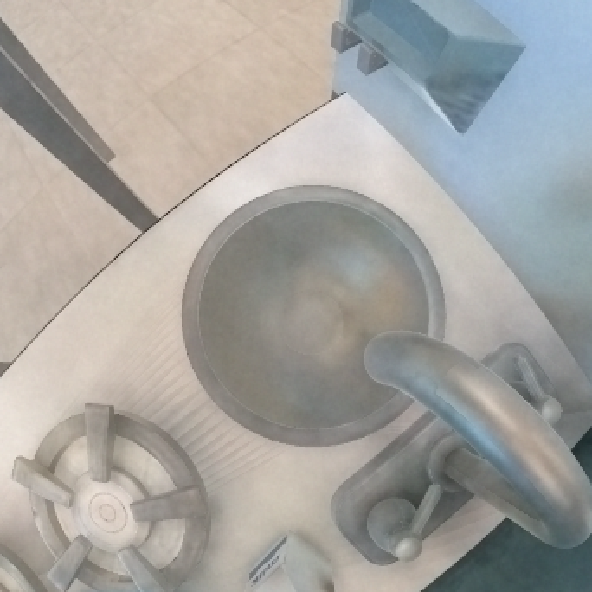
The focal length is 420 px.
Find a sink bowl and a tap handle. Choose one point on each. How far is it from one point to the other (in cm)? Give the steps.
Sink bowl: pixel (303, 319), depth ≈ 30.8 cm
Tap handle: pixel (402, 520), depth ≈ 20.0 cm
Gap in the image plane ≈ 12.1 cm
Depth gap = 30.8 − 20.0 = 10.8 cm
Total distance = √(gap in the image plane² + depth gap²) = √(12.1² + 10.8²) = 16.2 cm
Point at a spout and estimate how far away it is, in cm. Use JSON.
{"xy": [513, 437], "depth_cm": 8.7}
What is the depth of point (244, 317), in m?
0.293
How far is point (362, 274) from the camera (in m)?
0.297
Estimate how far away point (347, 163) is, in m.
0.257
